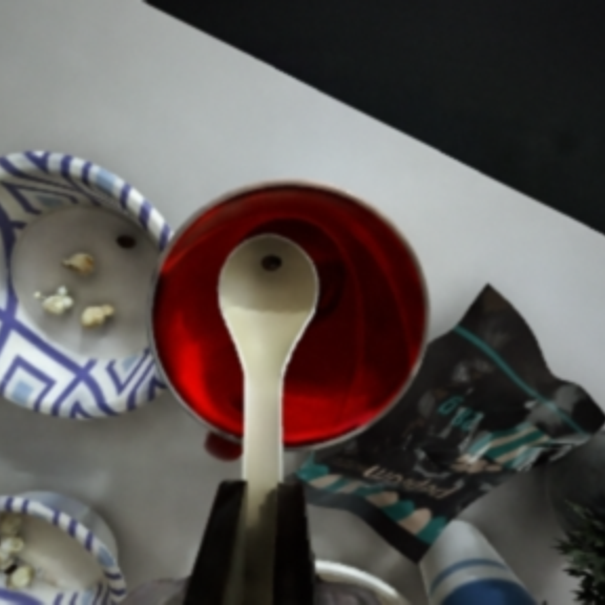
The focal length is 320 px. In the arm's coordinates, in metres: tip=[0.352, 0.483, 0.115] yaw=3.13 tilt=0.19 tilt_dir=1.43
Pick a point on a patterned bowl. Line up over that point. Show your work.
Patterned bowl: pixel (87, 555)
Where the gripper would land: (267, 445)
Error right in the picture ≈ -0.158 m
Error up in the picture ≈ -0.191 m
Picture right, in the arm's axes = (cos(yaw), sin(yaw)) = (cos(3.13), sin(3.13)) = (-1.000, 0.012)
Picture up, in the arm's axes = (-sin(yaw), cos(yaw)) = (-0.012, -1.000)
Move = error right × picture right + error up × picture up = -0.158 × (-1.000, 0.012) + (-0.191) × (-0.012, -1.000) = (0.160, 0.189) m
Goal = tip + move = (0.352, 0.483) + (0.160, 0.189) = (0.512, 0.672) m
Length of the move = √(0.160² + 0.189²) = 0.248 m
Lined up to begin with (within 0.02 m)? 0.248 ≥ 0.02, so no
